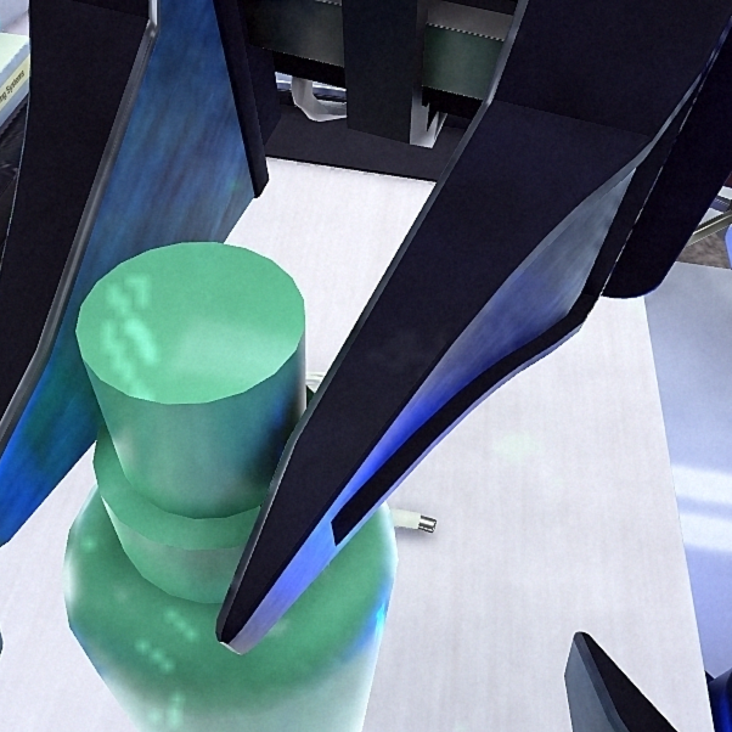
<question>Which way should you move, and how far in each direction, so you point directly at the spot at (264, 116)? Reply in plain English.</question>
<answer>Just 0.005 m to the left and 0.071 m up.</answer>
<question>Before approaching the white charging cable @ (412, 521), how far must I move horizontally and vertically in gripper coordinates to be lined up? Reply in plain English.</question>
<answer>The in-plane displacement from the gripper axis to the white charging cable @ (412, 521) amounts to 0.032 m to the right and 0.103 m down.</answer>
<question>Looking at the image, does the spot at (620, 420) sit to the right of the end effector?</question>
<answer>yes</answer>
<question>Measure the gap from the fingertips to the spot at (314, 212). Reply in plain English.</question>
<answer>0.347 m in a straight line.</answer>
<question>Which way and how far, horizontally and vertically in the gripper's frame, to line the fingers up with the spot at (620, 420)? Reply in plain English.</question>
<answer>The sideways and vertical offset from the gripper's axis to the spot at (620, 420) is 0.133 m to the right and 0.088 m down.</answer>
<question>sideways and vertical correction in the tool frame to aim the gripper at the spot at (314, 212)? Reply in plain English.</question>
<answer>To center the spot at (314, 212) on the tool axis, the gripper moves 0.021 m to the left and 0.022 m down.</answer>
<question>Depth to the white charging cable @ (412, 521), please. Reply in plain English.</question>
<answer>It's about 0.302 m away.</answer>
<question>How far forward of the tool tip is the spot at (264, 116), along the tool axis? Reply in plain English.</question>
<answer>Something like 0.050 m.</answer>
